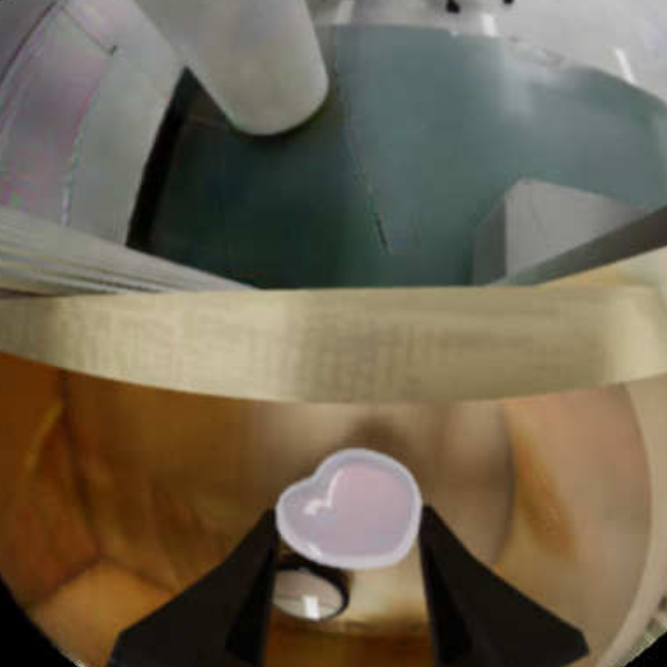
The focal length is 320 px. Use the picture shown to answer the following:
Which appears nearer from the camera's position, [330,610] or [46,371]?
[330,610]

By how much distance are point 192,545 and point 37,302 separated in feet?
0.606

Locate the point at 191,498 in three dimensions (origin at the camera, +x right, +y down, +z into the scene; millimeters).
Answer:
(-85, 100, 160)

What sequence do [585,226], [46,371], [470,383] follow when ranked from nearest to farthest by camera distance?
[470,383], [46,371], [585,226]

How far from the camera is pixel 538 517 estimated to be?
101 millimetres

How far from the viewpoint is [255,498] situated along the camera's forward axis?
0.153 metres

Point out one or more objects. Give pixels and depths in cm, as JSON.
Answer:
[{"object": "pink heart-shaped container", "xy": [348, 488], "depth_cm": 10.0}]

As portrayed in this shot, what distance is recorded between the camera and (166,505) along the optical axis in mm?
164

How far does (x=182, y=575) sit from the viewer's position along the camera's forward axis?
16.6 centimetres

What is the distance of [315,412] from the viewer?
0.147 m

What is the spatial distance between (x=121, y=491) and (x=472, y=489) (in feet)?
0.728

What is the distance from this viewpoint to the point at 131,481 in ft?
0.552

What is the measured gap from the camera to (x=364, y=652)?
0.130 metres

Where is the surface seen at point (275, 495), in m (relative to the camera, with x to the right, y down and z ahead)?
(-0.031, 0.086, 0.151)

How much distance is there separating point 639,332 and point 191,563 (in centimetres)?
25.1

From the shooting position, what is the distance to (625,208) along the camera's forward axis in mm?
334

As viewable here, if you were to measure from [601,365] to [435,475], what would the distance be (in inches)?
4.85

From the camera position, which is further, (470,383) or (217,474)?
(217,474)
